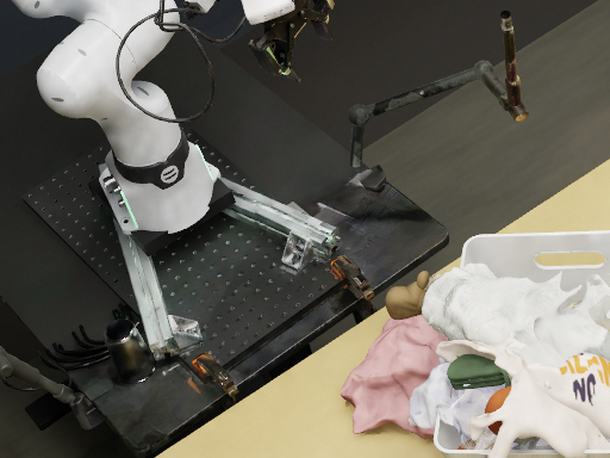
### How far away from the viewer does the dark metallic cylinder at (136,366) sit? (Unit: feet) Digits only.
9

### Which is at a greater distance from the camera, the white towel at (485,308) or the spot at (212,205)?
spot at (212,205)

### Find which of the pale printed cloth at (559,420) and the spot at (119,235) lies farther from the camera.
spot at (119,235)

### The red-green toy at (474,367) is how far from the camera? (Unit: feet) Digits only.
7

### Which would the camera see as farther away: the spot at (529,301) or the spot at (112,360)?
spot at (112,360)

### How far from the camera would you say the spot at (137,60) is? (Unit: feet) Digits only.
8

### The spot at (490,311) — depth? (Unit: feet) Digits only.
8

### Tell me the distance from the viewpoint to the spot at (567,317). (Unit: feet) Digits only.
8

